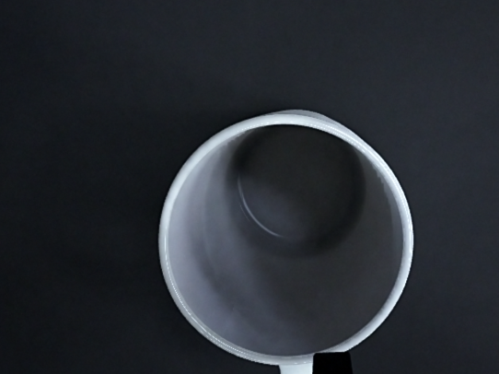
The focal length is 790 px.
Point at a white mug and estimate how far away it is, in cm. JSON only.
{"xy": [331, 242], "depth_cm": 37.3}
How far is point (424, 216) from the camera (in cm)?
38.1
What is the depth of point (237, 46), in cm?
37.1
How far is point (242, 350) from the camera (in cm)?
26.4
